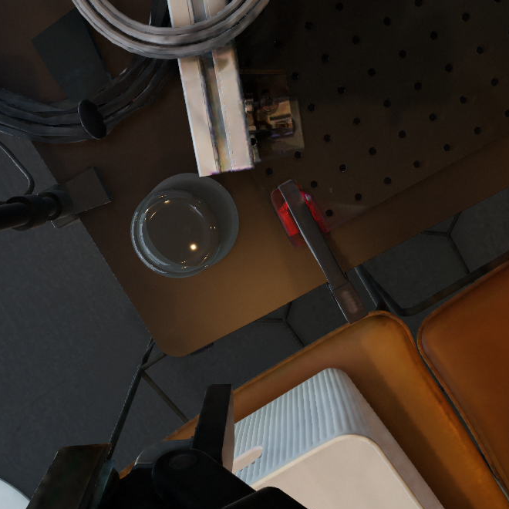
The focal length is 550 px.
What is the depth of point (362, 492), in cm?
60.3
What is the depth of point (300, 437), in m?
0.452
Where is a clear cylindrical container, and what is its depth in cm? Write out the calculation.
Location: (171, 233)
Edges: (150, 192), (218, 260)
Size in pixels = √((218 - 150)² + (260 - 192)²) = 96 px
Actual size ≈ 6.9 cm
Depth = focal length · actual size / size in pixels = 550 · 6.9 / 96 = 39.5 cm
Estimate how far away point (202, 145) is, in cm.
38.0
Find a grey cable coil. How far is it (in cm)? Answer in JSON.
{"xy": [170, 44], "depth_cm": 35.4}
